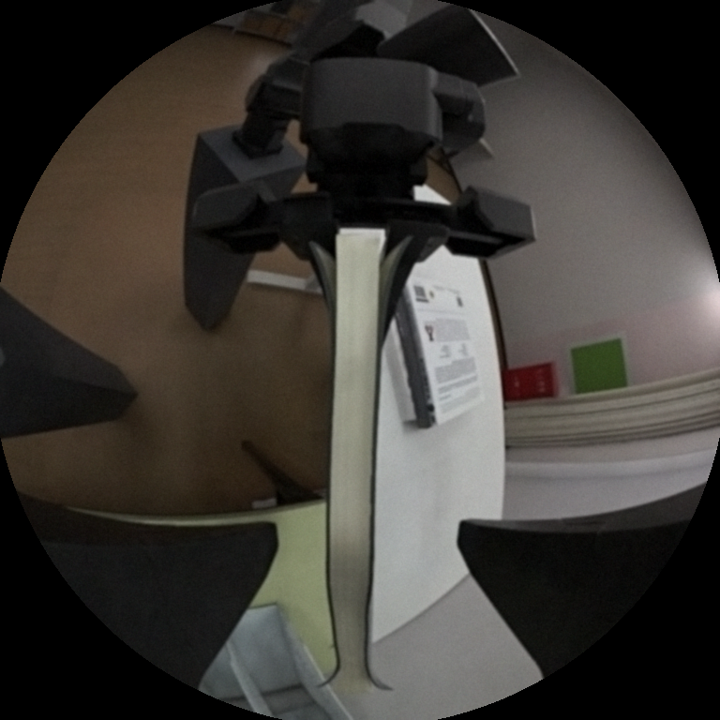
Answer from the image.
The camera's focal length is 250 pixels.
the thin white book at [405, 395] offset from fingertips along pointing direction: 33.9 centimetres
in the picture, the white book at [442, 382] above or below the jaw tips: Above
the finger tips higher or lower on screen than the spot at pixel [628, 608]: Higher
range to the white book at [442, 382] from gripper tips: 36.5 centimetres
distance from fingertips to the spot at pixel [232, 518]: 24.9 centimetres
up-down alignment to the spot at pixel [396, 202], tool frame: 13.9 centimetres up
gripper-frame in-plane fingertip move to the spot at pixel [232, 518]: 14.8 centimetres left, 10.1 centimetres down
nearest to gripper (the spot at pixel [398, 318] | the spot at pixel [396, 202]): The spot at pixel [396, 202]
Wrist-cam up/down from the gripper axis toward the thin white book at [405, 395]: Up
